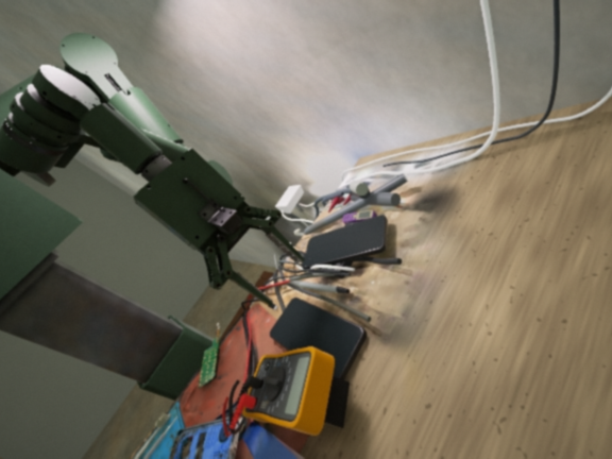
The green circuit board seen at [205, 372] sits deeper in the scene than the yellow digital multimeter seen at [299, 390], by 0.214 m.
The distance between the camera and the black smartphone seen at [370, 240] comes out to 0.436 m.
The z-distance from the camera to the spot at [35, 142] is 0.320 m.
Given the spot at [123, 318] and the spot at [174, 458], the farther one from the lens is the spot at [123, 318].
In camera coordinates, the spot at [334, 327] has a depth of 0.384 m.
